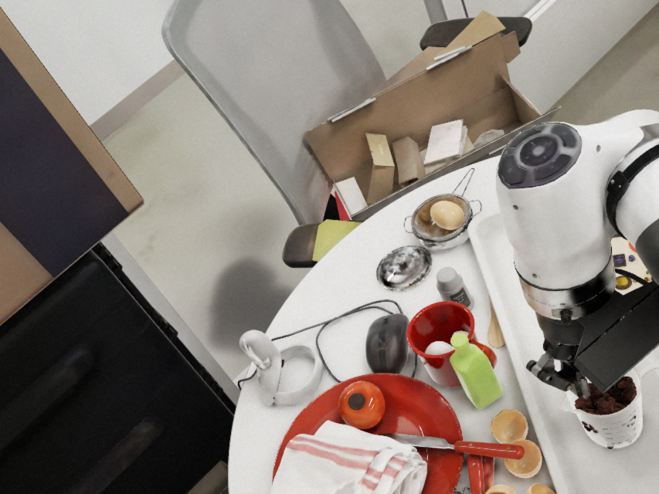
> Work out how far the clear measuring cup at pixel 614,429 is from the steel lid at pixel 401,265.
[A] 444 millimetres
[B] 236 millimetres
[A]
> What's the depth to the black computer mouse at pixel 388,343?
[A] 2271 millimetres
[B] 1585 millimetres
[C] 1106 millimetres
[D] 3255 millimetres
[C]
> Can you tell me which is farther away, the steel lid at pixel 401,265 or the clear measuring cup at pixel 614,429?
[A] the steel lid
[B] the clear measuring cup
[A]
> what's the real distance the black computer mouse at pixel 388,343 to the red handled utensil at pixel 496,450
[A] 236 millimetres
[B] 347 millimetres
[A]
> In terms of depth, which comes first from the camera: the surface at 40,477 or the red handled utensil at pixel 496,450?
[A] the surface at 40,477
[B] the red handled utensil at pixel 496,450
[B]
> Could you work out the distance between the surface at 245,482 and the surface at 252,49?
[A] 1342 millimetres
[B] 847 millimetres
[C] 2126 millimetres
[B]
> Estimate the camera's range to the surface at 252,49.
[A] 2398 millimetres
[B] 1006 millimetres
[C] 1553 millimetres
[C]
